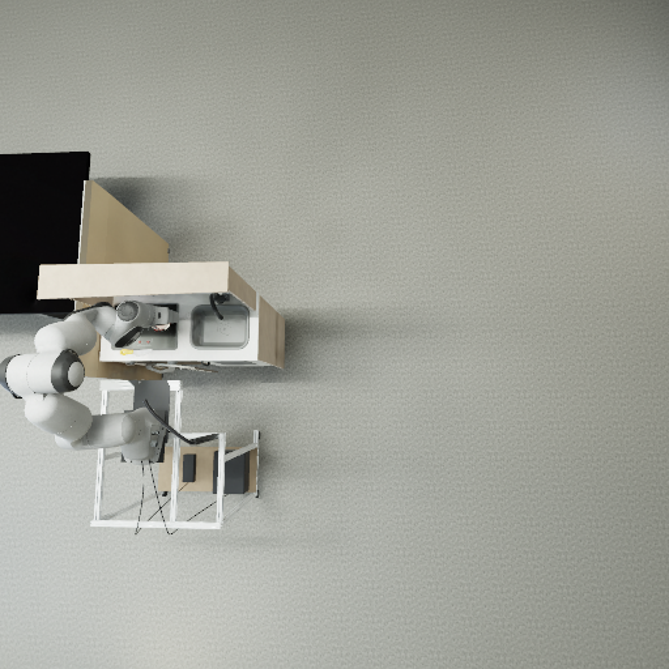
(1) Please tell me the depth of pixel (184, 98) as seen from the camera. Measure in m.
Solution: 2.81
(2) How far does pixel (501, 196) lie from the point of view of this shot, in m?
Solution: 2.60
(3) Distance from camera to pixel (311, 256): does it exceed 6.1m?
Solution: No
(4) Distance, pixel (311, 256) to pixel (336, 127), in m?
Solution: 0.78
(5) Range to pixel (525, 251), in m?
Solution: 2.55
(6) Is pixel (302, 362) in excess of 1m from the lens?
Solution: Yes
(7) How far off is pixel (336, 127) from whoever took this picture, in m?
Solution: 2.72
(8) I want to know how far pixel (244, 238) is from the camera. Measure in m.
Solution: 2.67
